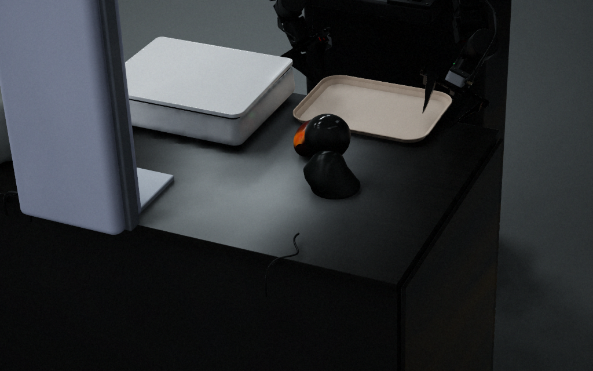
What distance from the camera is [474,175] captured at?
3.044 meters

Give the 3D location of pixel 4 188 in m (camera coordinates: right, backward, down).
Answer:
(-0.635, -3.005, 0.006)

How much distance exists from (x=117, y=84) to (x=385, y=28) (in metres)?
1.299

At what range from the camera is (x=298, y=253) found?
2747 mm

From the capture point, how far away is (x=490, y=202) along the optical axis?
3155 millimetres

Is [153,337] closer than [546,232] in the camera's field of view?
Yes

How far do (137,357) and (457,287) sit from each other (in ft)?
2.393

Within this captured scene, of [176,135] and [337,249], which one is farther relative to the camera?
[176,135]

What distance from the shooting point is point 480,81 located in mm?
3766

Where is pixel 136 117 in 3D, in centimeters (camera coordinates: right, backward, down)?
(-36.6, -316.0, -15.5)

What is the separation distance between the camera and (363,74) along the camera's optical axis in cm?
390.5

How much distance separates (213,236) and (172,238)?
91mm

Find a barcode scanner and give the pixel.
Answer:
(320, 169)

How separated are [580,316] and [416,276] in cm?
146.2

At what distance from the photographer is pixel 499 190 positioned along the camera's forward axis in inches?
126.34

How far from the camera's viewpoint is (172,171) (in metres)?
3.039

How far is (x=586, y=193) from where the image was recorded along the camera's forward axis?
15.137ft

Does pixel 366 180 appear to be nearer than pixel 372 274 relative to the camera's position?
No

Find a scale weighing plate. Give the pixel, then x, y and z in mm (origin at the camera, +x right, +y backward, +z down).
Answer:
(222, 86), at (-170, -3156, -226)
